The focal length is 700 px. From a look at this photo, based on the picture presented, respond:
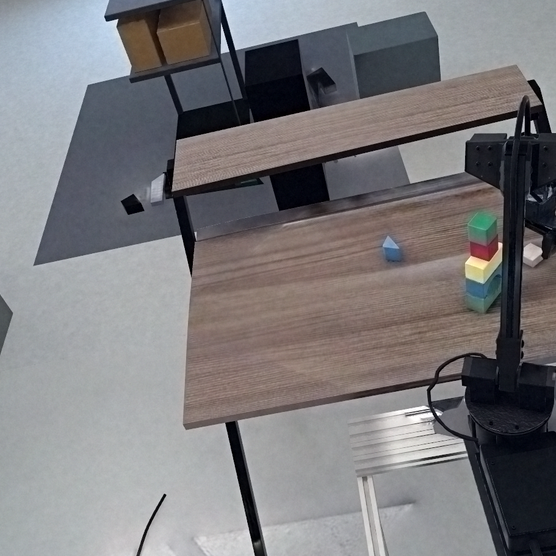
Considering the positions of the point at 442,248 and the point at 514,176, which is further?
the point at 442,248

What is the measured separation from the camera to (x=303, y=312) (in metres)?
1.119

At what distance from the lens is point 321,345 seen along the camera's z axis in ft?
3.481

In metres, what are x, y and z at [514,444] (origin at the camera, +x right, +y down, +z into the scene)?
(0.273, 0.191, 0.809)

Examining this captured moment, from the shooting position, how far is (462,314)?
1043 millimetres

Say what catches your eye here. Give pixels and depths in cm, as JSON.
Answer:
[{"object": "red cube", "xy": [491, 249], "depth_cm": 97.1}, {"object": "blue arch block", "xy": [470, 288], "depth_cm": 102.1}, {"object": "green cube", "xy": [477, 226], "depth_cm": 95.2}]

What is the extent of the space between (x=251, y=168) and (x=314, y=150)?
0.111 metres

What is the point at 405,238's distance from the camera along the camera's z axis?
1189 millimetres

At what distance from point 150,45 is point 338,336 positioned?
5.355 ft

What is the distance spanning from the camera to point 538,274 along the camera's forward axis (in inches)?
41.95

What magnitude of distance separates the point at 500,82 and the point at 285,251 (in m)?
0.478

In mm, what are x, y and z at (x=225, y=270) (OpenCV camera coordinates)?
(-92, -14, 1234)

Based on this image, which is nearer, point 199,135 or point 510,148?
point 510,148

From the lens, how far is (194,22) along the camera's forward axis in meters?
2.315

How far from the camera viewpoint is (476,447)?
86.4 cm

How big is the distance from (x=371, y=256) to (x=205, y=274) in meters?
0.291

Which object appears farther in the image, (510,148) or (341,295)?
(341,295)

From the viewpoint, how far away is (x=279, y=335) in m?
1.093
